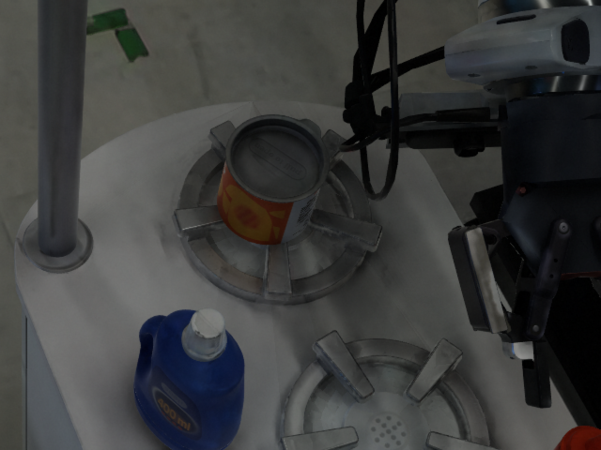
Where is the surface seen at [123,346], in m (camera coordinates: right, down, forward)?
(-0.112, 0.077, 0.917)

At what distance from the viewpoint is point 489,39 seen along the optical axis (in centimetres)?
74.9

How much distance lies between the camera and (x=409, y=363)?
3.060ft

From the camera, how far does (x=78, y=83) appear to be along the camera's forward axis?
780mm

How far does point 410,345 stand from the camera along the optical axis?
3.075 feet

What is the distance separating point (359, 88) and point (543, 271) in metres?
0.17

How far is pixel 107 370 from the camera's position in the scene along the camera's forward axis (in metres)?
0.91

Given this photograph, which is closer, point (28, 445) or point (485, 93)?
point (485, 93)

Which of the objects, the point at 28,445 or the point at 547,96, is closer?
the point at 547,96

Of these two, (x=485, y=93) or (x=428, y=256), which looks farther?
(x=428, y=256)

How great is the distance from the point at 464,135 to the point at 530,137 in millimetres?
88

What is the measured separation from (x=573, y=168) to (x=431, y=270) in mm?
215

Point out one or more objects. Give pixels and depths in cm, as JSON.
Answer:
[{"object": "labelled can", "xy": [233, 205], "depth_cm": 92.2}, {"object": "blue bottle", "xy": [200, 390], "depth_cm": 81.3}]

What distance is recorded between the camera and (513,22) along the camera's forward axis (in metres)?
0.76

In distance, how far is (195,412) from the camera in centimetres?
82.9

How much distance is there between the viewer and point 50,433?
1025mm

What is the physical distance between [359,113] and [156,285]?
0.585 ft

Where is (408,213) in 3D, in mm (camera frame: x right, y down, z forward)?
(74, -8, 1004)
